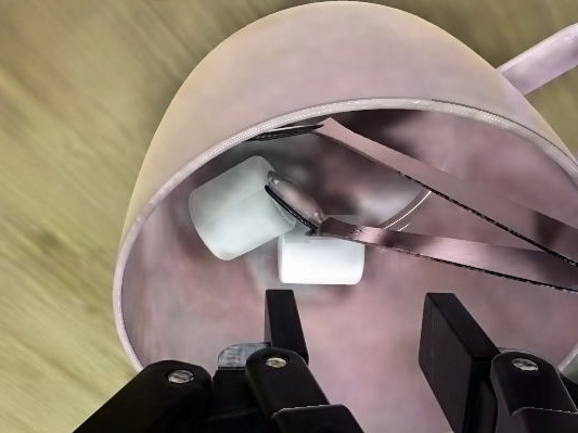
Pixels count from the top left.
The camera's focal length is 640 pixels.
**Horizontal and vertical move so the jaws point at the white marshmallow @ column 229, row 212? Use a full sentence.**
The planar move that aligns the end effector with the white marshmallow @ column 229, row 212 is 1.4 inches left and 0.7 inches up.

**Horizontal and vertical move so the jaws point at the point at column 419, row 424? Use a full sentence.**
The planar move that aligns the end effector with the point at column 419, row 424 is 1.0 inches right and 1.8 inches down.

**how far forward must the claw go to be level with the white marshmallow @ column 229, row 212
Use a full sentence.**
The fingertips would draw even with the white marshmallow @ column 229, row 212 after a forward move of 1.9 inches.

